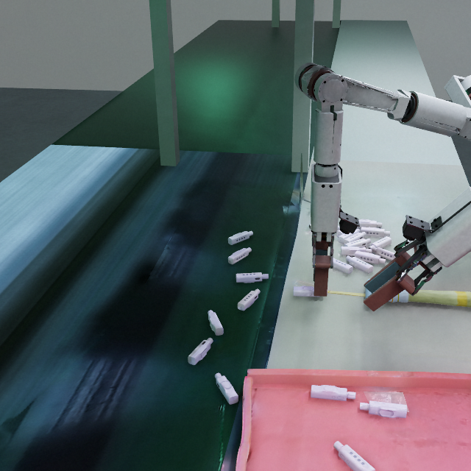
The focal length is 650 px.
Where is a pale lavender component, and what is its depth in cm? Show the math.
Pixel: (383, 406)
Endpoints: (359, 406), (406, 412)
Span in the image = √((406 − 359)² + (412 − 406)²) = 47 px
True span ≈ 5.6 cm
Distance = focal length × true span ÷ span in the image = 650 × 5.6 ÷ 47 = 77.4 cm
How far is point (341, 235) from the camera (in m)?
1.25
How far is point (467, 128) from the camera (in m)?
1.06
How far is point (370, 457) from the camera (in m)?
0.74
